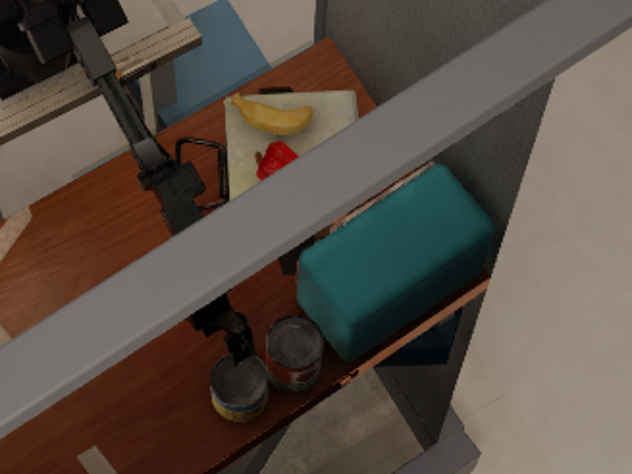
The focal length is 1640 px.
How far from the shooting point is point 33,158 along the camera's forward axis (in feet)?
9.39

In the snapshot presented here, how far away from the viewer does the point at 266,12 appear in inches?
118.30

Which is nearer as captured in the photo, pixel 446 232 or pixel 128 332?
pixel 128 332

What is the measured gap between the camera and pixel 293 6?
9.881 ft

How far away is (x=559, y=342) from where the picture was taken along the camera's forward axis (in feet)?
9.03

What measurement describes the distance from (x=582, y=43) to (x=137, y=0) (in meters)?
0.89

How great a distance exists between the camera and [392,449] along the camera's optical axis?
8.739 ft

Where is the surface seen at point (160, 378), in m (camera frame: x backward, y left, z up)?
(-1.914, 0.181, -0.165)

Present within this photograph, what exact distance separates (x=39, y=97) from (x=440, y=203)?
543 millimetres

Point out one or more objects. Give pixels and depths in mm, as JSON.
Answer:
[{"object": "yellow banana", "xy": [247, 108], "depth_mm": 1917}]

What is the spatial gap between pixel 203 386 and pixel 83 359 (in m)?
0.68

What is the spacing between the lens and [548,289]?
2791 mm

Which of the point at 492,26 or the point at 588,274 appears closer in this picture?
the point at 492,26

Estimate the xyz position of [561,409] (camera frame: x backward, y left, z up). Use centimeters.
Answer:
(-270.3, -40.0, -28.1)

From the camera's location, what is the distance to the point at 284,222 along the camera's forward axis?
4.235 ft

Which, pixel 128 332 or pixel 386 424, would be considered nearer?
pixel 128 332

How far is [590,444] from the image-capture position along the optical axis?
2.68 metres

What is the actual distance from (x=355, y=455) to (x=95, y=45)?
1128mm
